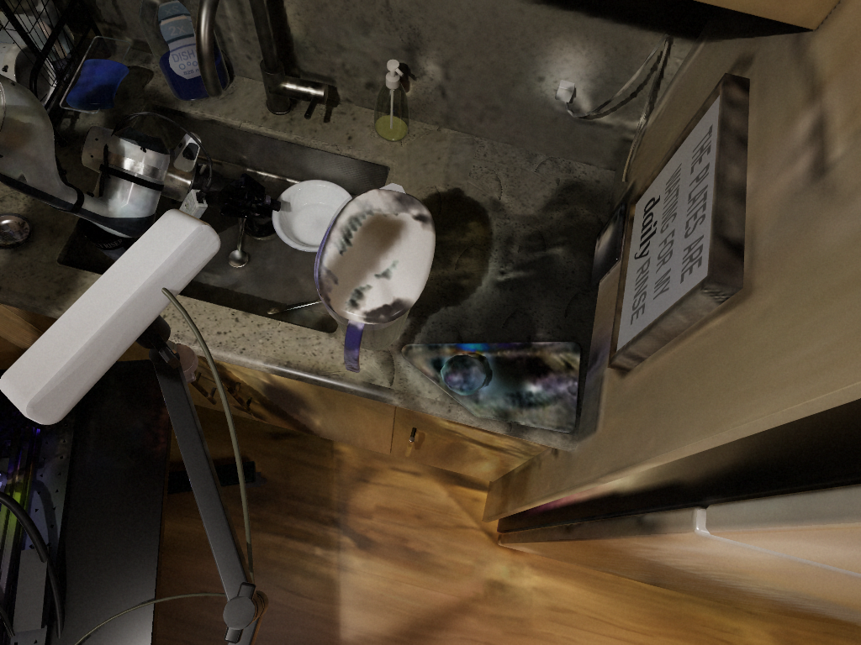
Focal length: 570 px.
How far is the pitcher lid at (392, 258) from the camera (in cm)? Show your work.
Actual size ≈ 15.0 cm
Edge pixels: (327, 236), (430, 271)
Size in the image = sqrt((430 - 327)^2 + (271 - 236)^2) = 109 px
Depth = focal length * actual size / size in the image = 570 * 15.0 / 109 = 78.4 cm
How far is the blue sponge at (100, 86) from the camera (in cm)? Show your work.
Actual size ≈ 7.6 cm
Edge pixels: (79, 77), (115, 93)
Size in the image = sqrt((115 - 79)^2 + (93 - 77)^2) = 39 px
Depth = focal length * actual size / size in the image = 570 * 7.6 / 39 = 111.1 cm
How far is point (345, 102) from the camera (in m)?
1.196
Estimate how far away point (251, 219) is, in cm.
127.7
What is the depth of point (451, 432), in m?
1.188
